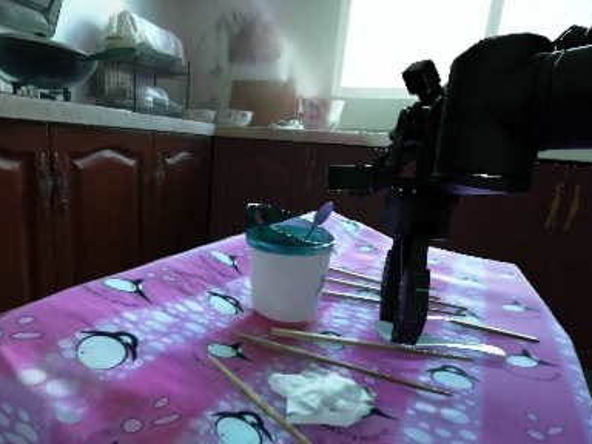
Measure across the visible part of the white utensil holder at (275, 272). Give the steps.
Actual span ≈ 10.8 cm
Edges: (249, 257), (326, 276)
Apparent span = √((326 - 249)² + (276 - 257)²) = 79 px
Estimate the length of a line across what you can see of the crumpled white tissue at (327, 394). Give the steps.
Actual span ≈ 9.4 cm
Edges: (277, 392), (374, 397)
Apparent span = √((374 - 277)² + (397 - 392)²) = 97 px
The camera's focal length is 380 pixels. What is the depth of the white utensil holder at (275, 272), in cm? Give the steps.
Depth = focal length × actual span / apparent span = 380 × 10.8 / 79 = 51.9 cm
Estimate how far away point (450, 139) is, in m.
0.327
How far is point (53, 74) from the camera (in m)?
1.156
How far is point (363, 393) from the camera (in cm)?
36.5
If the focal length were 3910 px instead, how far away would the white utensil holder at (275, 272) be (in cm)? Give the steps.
Depth = focal length × actual span / apparent span = 3910 × 10.8 / 79 = 534.5 cm
